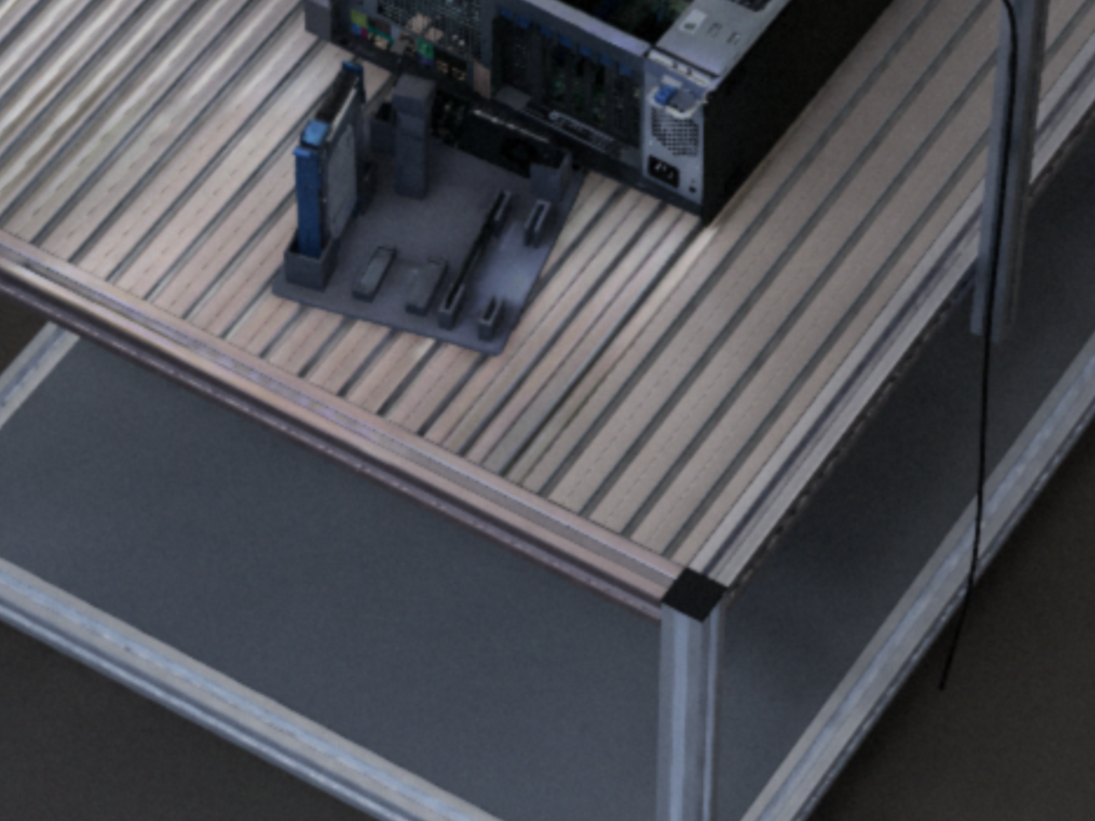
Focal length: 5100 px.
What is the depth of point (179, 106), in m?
4.52
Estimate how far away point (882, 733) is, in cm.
488.4
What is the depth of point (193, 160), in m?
4.48
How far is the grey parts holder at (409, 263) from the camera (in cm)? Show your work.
True size ≈ 17.4 cm
Opposite edges: (359, 190), (538, 278)
Apparent size = sqrt((538 - 359)^2 + (278 - 190)^2) = 199 px
Depth = focal length * true size / apparent size = 5100 * 17.4 / 199 = 445.9 cm
